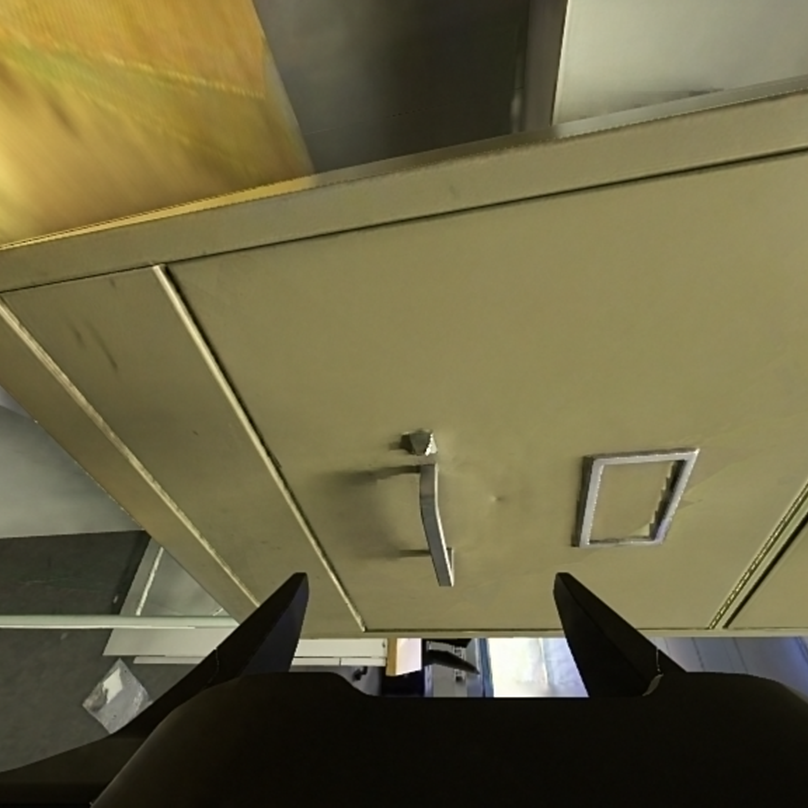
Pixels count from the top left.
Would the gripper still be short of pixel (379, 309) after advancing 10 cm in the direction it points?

No.

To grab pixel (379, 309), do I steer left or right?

Left.

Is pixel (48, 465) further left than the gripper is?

Yes.

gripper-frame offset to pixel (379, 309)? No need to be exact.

Left: 2 cm, up: 9 cm, forward: 6 cm.

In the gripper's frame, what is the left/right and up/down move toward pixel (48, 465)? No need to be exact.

Left: 36 cm, down: 6 cm.

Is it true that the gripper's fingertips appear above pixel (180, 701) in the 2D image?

Yes.

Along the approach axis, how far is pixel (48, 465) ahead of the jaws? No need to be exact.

About 21 cm.

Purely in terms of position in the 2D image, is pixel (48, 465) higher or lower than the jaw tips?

Higher.

